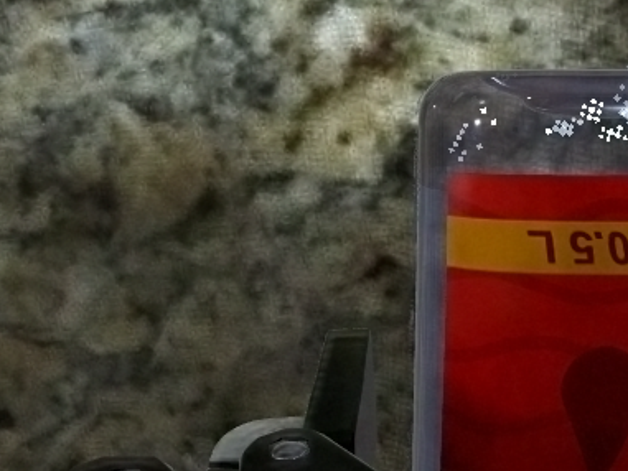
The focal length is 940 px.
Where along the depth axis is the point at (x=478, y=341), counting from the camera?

Roughly 13.9 cm from the viewpoint.

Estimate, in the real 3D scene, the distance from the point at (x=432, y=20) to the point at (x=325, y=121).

It's about 3.0 cm.

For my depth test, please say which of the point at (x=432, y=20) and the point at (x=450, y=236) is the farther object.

Looks like the point at (x=432, y=20).

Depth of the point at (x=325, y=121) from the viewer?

The camera is 19.8 cm from the point at (x=325, y=121).

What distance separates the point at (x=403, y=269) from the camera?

Estimated at 20.0 cm.

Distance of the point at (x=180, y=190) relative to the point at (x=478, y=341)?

8.8 cm or so.

